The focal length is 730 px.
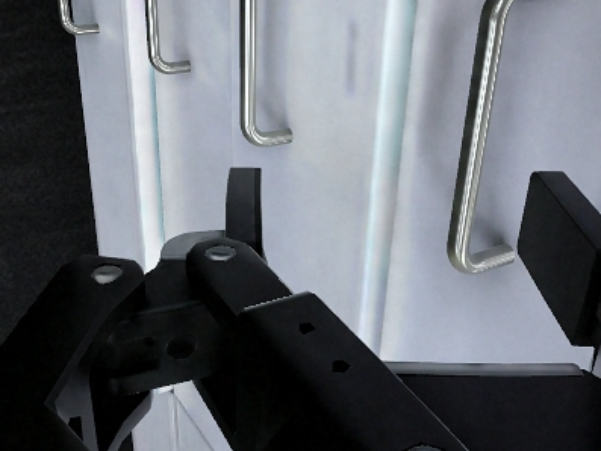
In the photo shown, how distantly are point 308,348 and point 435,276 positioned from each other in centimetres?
23.6

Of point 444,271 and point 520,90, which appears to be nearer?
point 520,90

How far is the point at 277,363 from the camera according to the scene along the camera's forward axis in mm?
92

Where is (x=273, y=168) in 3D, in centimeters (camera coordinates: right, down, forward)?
(-1.5, -3.1, 40.6)

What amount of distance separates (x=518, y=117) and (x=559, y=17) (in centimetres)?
3.7

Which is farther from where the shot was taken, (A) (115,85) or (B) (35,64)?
(B) (35,64)

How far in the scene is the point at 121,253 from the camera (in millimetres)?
682

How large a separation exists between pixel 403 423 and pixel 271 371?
2.0 cm

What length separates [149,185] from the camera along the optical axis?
1.950 feet

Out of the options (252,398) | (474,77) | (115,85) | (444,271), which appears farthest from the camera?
(115,85)

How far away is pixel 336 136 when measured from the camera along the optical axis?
345 millimetres

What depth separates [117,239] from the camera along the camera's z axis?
68.5 cm

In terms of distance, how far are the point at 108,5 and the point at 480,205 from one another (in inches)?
15.05

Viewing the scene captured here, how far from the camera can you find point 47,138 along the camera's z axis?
2.624 feet

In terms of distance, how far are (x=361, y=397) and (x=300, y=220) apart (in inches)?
12.15

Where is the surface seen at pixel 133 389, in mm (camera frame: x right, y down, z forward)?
(-28, 27, 121)

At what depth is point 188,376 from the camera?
12.4 centimetres

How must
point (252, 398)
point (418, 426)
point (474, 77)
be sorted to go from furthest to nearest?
point (474, 77) → point (252, 398) → point (418, 426)

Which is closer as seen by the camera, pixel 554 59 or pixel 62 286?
pixel 62 286

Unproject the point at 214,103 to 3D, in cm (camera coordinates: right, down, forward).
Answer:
(-5.6, -7.9, 47.3)

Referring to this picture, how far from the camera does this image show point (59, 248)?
0.86m

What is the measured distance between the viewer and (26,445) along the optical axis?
8.2 cm

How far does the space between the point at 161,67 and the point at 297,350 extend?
415 millimetres
